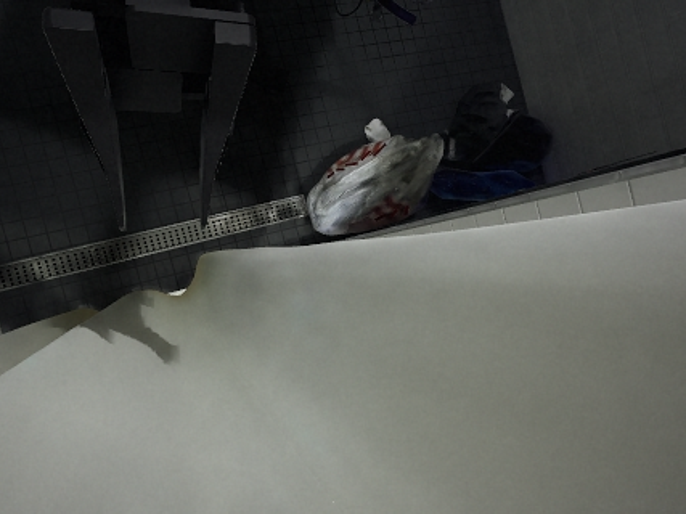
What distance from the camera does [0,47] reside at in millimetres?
1406

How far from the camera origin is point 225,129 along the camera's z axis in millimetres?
285

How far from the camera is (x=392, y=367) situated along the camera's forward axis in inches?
8.45

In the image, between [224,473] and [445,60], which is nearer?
[224,473]

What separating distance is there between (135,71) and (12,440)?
0.201 m

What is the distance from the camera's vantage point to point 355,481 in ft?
0.676

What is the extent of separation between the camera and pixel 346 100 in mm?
1745

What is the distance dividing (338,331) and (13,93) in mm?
1544

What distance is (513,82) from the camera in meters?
1.981

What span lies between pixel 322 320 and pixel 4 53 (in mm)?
1570

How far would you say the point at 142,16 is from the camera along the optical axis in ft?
0.776

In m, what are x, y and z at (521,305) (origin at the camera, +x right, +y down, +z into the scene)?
(0.052, 0.014, 0.150)

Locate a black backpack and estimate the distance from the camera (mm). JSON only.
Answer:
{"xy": [526, 143], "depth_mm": 1776}

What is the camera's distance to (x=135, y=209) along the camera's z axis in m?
1.502

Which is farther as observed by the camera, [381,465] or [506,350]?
[381,465]

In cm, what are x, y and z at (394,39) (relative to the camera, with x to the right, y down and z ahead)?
(18.3, -77.9, 181.8)

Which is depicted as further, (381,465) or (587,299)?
(381,465)

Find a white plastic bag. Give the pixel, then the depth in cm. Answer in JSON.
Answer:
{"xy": [352, 193], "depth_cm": 141.4}

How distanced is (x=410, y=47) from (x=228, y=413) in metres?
1.742
